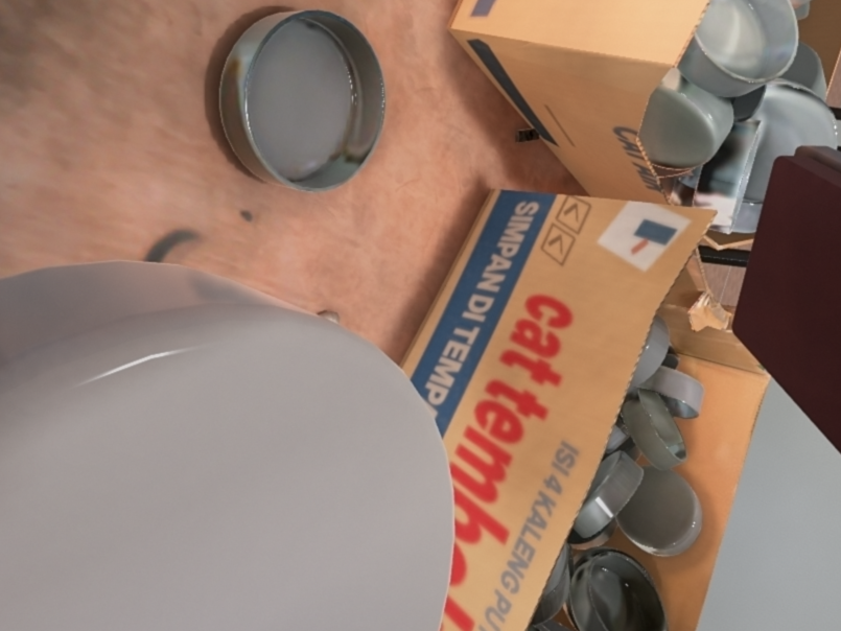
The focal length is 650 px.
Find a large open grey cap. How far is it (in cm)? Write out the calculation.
Position in the image: (302, 134)
Endpoints: (302, 10), (302, 190)
Apparent size = 190 - 10 = 180 px
Physical size ≈ 11.6 cm
Distance = focal length * physical size / apparent size = 650 * 11.6 / 180 = 41.9 cm
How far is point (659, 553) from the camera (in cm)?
72.0
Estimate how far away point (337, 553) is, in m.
0.102
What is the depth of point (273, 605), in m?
0.094
